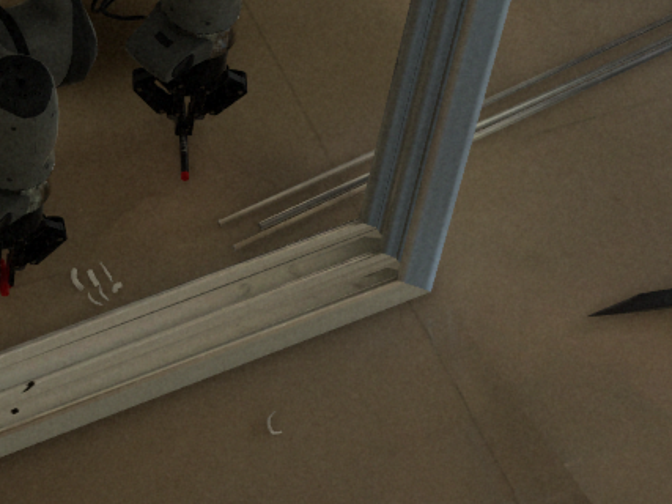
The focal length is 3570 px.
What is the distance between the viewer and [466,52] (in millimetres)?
3619

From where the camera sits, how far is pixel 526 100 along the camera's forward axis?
4165 mm

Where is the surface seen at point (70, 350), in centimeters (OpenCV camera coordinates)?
(-28.7, 10.6, 385.6)

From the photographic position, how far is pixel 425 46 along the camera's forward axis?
3.73 meters

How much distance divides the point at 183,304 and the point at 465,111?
1.360ft

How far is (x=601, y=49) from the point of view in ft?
13.85

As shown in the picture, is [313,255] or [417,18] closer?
[417,18]

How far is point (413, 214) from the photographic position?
3.85 metres

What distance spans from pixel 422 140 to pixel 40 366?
0.48m

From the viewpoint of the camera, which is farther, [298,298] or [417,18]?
[298,298]

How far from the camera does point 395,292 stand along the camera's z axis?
3.96 metres

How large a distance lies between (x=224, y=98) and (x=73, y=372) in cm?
39.2

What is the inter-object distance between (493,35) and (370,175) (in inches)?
13.66

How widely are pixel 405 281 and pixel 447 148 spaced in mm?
239

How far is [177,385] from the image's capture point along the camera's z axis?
387.0 centimetres

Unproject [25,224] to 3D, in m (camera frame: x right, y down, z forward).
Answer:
(-0.329, -0.029, 3.784)

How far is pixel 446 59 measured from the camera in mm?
3694

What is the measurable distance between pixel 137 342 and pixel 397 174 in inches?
13.14

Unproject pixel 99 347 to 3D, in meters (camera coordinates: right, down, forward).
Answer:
(-0.256, 0.103, 3.863)

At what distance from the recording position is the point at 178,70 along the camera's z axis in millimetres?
3875
